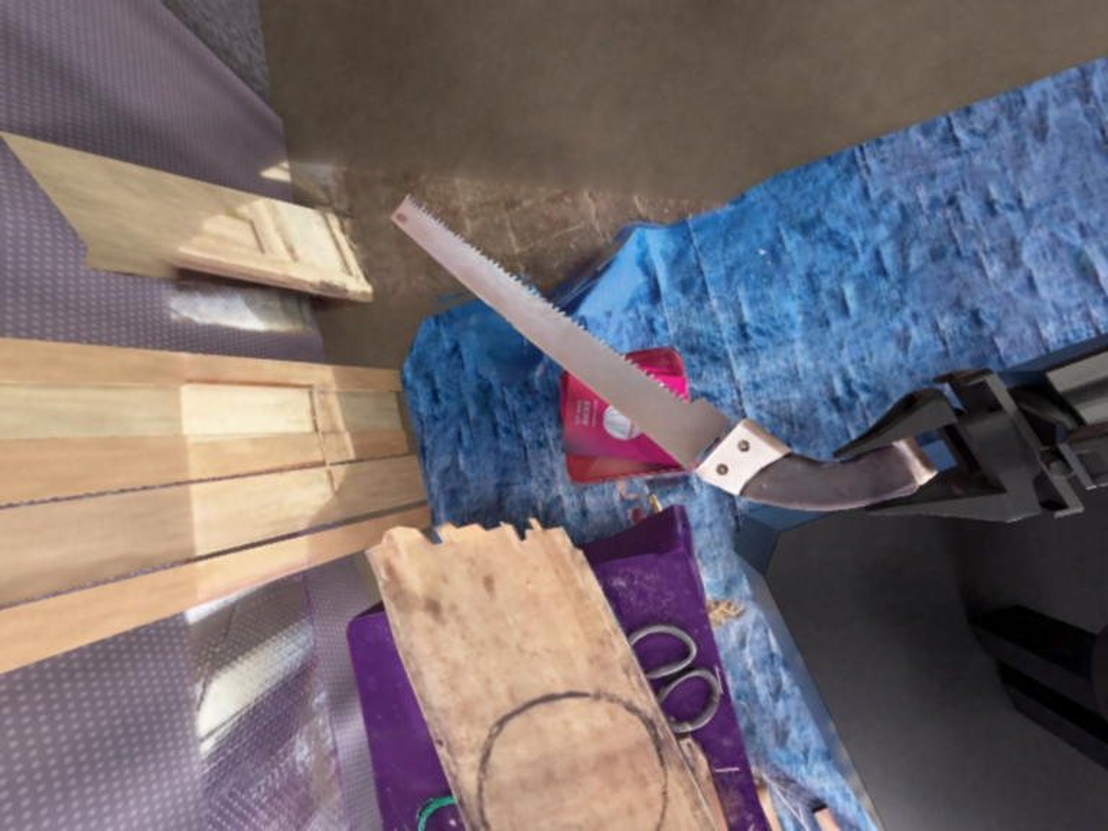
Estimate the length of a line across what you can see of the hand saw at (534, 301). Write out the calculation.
True size ≈ 41.1 cm
Edges: (407, 196), (709, 445)
Apparent size = sqrt((709 - 407)^2 + (445 - 196)^2) = 391 px
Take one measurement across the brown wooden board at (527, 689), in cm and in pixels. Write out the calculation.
True size ≈ 23.1 cm
Edges: (428, 728), (633, 649)
Apparent size = sqrt((633 - 428)^2 + (728 - 649)^2) = 220 px
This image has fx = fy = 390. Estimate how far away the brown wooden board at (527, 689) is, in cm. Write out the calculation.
Depth = focal length * true size / apparent size = 390 * 23.1 / 220 = 41.0 cm
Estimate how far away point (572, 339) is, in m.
0.38
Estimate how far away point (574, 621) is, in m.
0.41
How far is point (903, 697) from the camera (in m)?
0.65
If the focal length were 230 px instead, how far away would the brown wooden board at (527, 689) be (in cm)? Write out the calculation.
Depth = focal length * true size / apparent size = 230 * 23.1 / 220 = 24.1 cm
